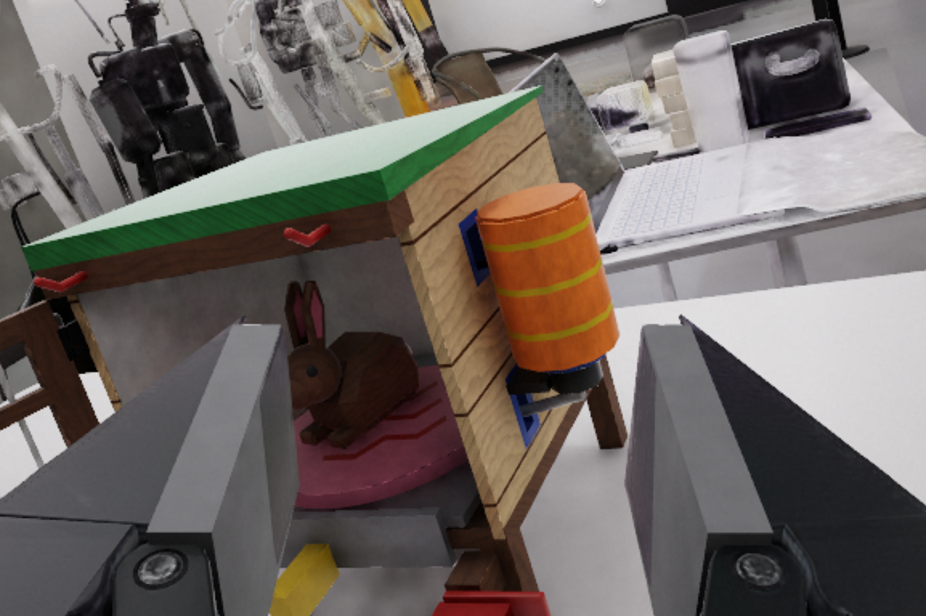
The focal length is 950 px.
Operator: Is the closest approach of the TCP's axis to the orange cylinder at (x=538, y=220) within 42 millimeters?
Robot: no
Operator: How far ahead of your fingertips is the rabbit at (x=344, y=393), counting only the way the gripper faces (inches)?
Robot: 11.3 inches
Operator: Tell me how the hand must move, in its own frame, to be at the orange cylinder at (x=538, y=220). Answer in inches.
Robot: right by 1.1 inches, down by 3.4 inches, forward by 9.3 inches
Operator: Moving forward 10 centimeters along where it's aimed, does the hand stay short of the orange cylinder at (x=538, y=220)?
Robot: yes
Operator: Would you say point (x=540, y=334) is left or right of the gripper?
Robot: right
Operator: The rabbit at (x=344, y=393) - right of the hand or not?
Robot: no
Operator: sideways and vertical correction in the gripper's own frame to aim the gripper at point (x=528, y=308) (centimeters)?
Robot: right by 2.6 centimeters, down by 12.3 centimeters
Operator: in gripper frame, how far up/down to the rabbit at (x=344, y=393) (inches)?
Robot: down by 8.1 inches
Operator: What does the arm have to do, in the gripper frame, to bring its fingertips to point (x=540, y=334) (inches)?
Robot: right by 1.2 inches, down by 5.3 inches, forward by 9.0 inches
